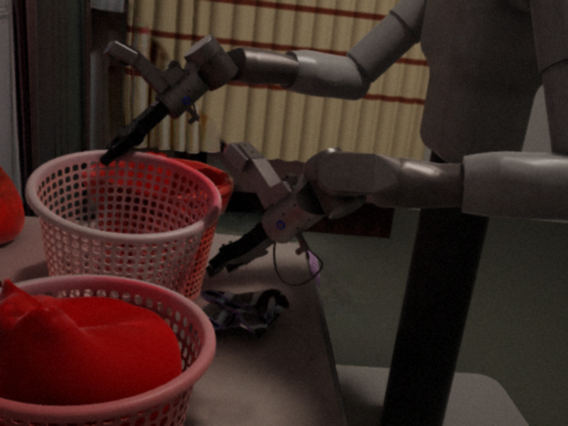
more remote of pixel (172, 235) and pixel (368, 276): pixel (368, 276)
Euclidean the pink basket @ (172, 298)–the towel @ (220, 315) (m): 0.5
the towel @ (220, 315) vs the pink basket @ (172, 298) depth delta (m): 0.5
